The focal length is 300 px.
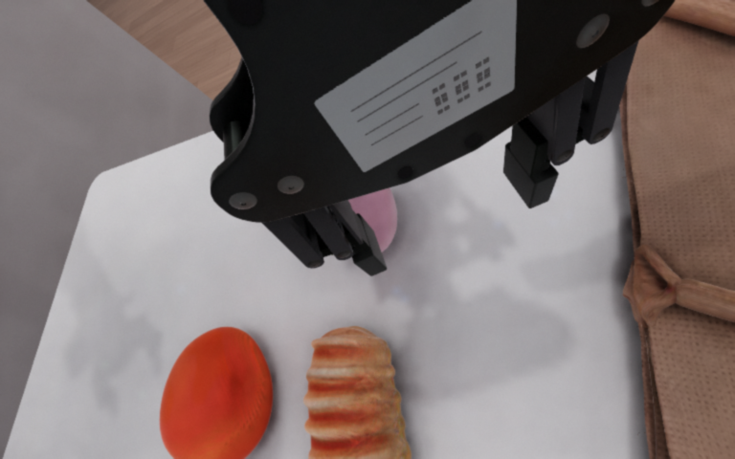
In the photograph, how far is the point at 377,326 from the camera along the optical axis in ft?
0.712

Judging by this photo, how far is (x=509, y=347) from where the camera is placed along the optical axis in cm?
18.0

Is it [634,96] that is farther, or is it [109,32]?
[109,32]

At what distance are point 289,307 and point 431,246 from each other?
129 millimetres

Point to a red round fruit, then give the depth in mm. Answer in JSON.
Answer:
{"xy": [234, 384], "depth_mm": 214}

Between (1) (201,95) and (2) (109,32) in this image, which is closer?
(2) (109,32)

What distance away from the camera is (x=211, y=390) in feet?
0.665

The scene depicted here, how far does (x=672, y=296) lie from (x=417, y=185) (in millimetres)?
155

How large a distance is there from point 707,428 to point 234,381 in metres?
0.252

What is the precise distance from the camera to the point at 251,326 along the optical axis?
0.264 metres

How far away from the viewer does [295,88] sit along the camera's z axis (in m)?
0.045

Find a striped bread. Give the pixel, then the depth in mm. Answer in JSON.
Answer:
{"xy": [350, 410], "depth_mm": 170}

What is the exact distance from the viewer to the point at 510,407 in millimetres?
171

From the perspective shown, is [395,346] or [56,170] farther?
[56,170]

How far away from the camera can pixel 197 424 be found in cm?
19.6

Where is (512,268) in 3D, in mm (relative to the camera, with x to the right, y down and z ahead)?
(93, 25, 192)

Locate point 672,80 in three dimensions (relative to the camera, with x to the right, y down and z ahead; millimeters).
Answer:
(170, -83, 167)

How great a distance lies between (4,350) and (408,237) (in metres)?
0.908

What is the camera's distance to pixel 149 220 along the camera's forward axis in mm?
378
